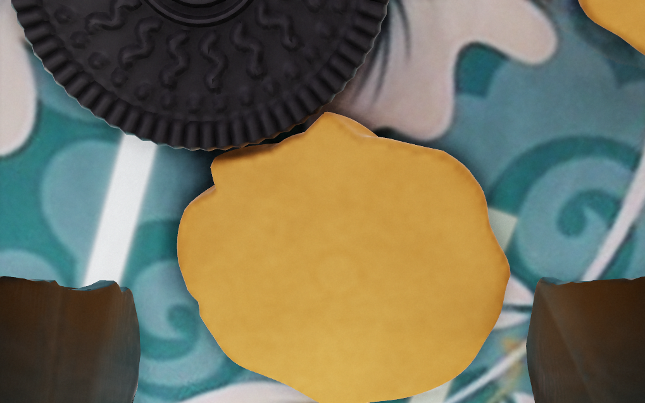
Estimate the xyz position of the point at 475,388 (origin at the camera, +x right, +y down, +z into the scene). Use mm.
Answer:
(23, 28, 115)

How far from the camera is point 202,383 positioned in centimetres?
11.5

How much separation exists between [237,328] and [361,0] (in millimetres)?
46

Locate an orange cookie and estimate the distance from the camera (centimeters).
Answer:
[379,263], 9.8 centimeters

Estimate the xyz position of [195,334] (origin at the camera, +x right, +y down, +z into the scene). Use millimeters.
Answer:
(-19, 20, 113)

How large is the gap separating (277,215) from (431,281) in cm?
2.1

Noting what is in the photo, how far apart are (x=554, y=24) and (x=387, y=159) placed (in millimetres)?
31

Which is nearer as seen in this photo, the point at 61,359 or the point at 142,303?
the point at 61,359

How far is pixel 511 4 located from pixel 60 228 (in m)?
0.070

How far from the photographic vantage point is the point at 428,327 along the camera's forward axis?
100 mm

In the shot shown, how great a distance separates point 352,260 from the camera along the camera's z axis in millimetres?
99

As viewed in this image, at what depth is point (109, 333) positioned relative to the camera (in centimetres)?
8.4

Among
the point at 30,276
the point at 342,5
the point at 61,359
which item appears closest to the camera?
the point at 61,359

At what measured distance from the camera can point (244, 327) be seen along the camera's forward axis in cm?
10.4

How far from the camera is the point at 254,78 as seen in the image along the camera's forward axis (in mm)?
93

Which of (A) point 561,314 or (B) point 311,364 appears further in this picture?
(B) point 311,364

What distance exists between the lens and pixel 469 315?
3.89 inches

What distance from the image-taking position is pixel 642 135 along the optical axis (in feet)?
0.348
